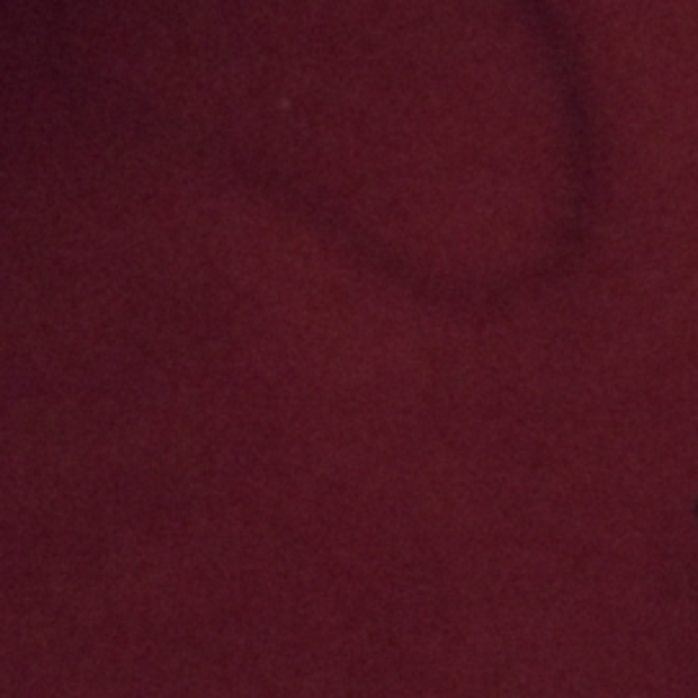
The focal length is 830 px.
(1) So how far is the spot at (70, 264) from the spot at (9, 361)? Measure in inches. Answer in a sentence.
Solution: Measured point to point, the spot at (70, 264) and the spot at (9, 361) are 0.6 inches apart.
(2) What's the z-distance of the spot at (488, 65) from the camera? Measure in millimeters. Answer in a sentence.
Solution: The spot at (488, 65) lies at roughly 120 millimeters from the camera.
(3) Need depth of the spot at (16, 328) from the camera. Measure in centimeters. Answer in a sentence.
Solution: The spot at (16, 328) lies at roughly 10.6 centimeters from the camera.
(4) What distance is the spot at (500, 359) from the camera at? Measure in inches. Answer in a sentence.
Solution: Measured from the camera, the spot at (500, 359) is 4.8 inches away.
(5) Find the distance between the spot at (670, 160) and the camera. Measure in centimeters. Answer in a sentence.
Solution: From the viewpoint of this photo, the spot at (670, 160) is 10.8 centimeters away.
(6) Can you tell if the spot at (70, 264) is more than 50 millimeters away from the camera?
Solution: Yep.
